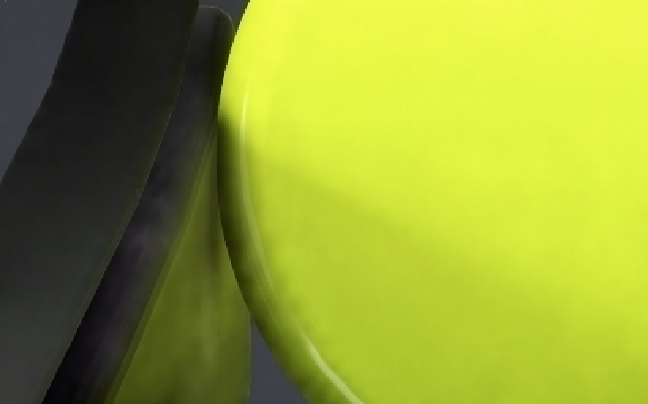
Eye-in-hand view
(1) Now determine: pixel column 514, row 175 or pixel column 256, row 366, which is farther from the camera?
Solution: pixel column 256, row 366
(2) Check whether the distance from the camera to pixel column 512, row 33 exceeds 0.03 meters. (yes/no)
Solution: yes
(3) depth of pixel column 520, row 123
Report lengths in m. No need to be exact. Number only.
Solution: 0.07
